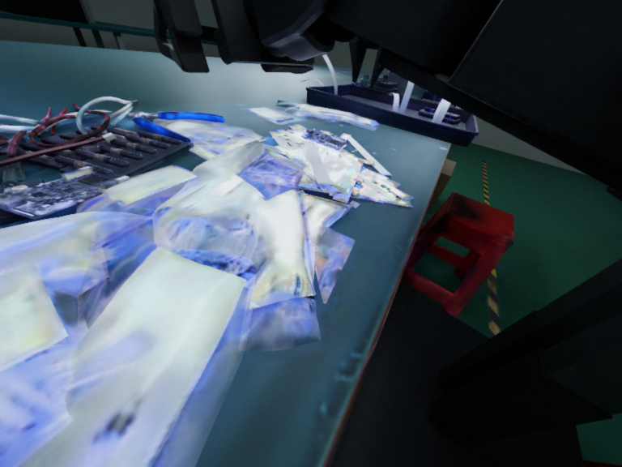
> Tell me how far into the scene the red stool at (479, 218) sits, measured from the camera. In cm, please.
91.4 cm
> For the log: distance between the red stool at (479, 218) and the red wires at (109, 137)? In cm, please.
115.0 cm
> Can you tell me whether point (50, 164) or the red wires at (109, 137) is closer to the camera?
Point (50, 164)
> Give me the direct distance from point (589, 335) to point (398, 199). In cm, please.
35.3 cm
